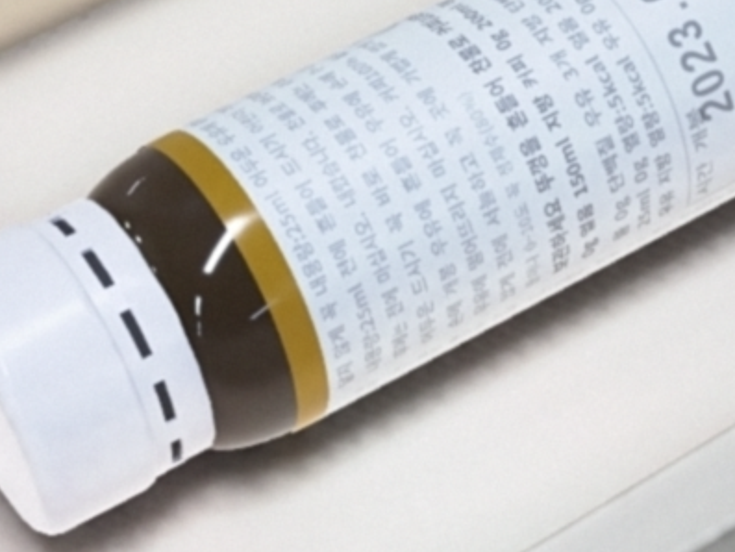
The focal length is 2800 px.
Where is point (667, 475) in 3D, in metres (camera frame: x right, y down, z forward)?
(0.019, 0.013, 0.176)

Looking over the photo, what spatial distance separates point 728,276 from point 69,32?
63mm

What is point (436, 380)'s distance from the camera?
0.22 meters

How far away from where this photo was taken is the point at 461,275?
7.98 inches

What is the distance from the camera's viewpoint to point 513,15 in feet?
0.68

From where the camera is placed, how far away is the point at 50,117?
0.783ft

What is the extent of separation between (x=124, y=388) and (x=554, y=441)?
1.40 inches

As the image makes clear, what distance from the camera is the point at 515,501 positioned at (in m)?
0.21

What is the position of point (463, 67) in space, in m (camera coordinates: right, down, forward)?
(0.007, -0.015, 0.204)

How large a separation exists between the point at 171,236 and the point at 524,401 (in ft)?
0.11

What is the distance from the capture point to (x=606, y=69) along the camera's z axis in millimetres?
205

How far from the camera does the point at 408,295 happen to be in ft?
0.66

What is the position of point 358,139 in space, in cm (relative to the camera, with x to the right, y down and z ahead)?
(-0.1, -1.0, 20.0)

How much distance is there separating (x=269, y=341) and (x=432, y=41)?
0.03 metres

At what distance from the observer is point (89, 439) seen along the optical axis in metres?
0.19

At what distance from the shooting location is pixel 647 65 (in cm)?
20.6
